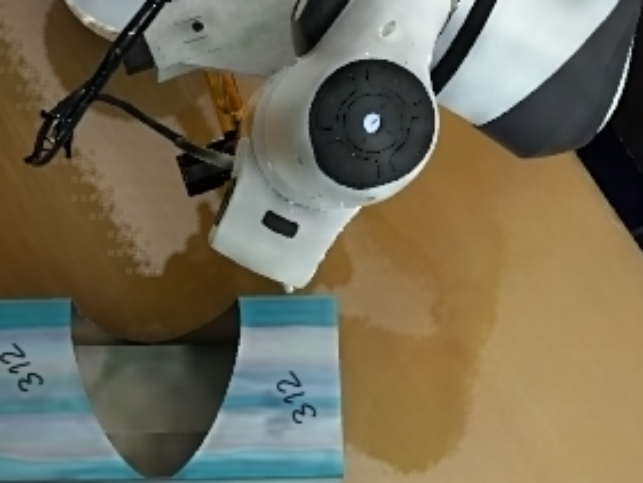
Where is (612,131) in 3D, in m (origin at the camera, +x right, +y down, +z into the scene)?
(0.280, -0.106, 2.789)

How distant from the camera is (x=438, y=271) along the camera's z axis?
1.935 m

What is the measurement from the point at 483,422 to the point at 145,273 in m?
0.243

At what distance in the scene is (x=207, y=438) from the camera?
177.4 cm

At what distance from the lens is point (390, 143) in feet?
5.121

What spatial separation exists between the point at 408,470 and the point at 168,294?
0.196 m

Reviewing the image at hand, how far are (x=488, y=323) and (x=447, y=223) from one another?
0.076m

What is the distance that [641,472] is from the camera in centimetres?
189.7

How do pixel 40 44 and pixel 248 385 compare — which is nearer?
pixel 248 385

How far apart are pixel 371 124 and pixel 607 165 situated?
4.069ft

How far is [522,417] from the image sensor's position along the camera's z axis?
1.903m

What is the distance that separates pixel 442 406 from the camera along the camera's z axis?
1901 mm

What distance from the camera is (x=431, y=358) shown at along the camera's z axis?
1.912 m

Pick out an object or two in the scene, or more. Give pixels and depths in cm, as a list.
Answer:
- striped cardboard box [14, 371]: 177.8 cm

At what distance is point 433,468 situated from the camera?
6.183ft

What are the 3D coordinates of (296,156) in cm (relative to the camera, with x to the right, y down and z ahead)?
(-1.4, -4.6, 158.0)

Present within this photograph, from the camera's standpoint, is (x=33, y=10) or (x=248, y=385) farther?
(x=33, y=10)
